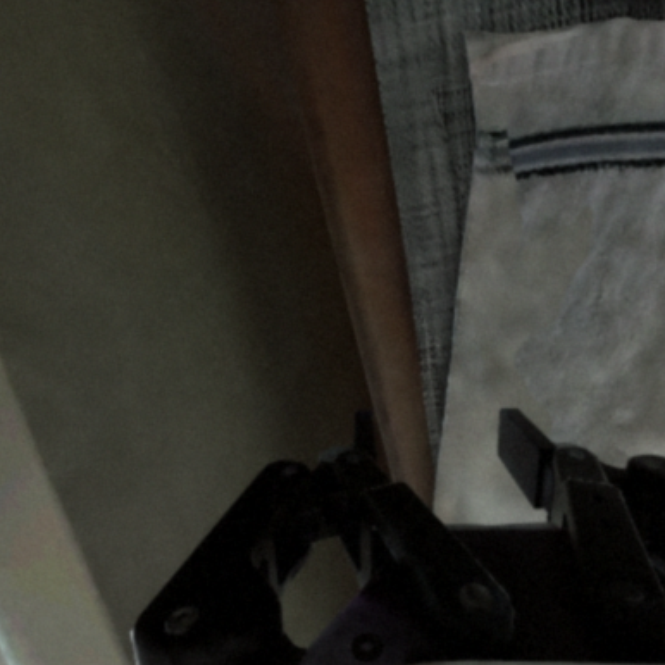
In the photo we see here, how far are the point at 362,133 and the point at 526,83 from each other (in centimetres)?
7.0

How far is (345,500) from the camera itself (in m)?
0.112

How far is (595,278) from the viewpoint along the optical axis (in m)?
0.168

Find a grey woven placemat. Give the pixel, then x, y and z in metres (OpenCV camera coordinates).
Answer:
(435, 150), at (0.046, -0.080, 0.177)

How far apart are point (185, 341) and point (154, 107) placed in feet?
0.395

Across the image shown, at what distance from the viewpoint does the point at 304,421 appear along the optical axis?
325 mm

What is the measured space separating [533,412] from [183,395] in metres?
0.164

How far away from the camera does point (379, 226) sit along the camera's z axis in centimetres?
19.2

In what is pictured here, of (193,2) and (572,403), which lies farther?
(193,2)

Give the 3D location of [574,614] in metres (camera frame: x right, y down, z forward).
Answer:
(0.042, 0.049, 0.065)

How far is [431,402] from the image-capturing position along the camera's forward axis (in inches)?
7.80

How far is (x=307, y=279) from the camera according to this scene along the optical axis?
16.47 inches

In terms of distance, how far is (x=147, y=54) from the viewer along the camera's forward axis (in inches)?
8.57

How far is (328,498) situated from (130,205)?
148mm

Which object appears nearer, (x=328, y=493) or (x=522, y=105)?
(x=328, y=493)

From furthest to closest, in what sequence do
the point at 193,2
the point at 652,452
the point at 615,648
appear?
the point at 193,2, the point at 652,452, the point at 615,648

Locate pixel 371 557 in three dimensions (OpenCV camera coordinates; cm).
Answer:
(0.9, 5.4, 9.2)

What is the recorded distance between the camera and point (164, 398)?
17.3 centimetres
